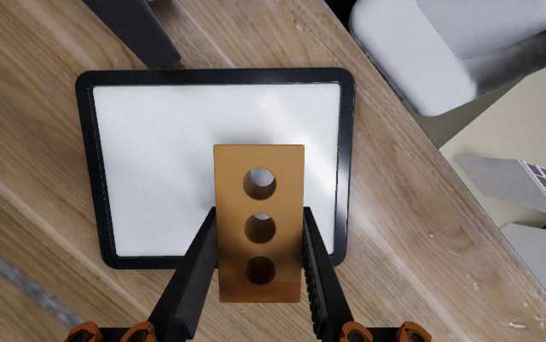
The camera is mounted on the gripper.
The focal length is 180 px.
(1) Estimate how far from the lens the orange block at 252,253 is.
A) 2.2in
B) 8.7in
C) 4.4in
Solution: C
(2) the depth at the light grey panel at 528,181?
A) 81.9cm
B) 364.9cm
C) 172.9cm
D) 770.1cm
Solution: A
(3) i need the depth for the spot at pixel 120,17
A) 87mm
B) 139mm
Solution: A
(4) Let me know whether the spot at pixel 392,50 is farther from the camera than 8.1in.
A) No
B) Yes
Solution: B
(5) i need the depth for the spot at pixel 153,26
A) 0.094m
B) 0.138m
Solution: A
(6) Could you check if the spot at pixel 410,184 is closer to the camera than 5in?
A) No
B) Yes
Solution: A
